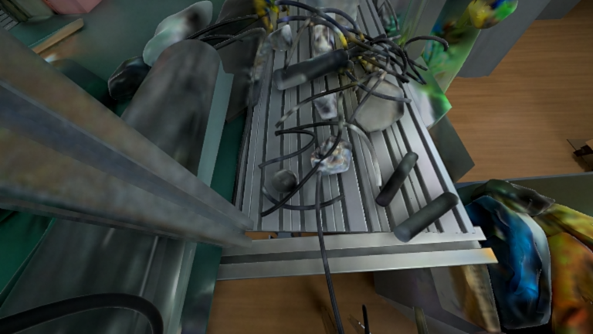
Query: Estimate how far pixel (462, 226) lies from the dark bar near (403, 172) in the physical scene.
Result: ~8.8 cm.
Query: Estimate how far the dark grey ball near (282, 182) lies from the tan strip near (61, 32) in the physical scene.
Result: ~69.5 cm.
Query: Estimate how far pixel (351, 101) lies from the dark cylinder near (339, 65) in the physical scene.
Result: ~7.4 cm.
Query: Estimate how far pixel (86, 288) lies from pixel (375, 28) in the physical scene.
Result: ~58.2 cm.
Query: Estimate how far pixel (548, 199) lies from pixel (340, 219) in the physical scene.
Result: ~47.2 cm.
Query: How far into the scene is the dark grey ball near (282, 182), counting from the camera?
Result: ~21.3 cm.
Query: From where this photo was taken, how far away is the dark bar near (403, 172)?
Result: ~22.5 cm.
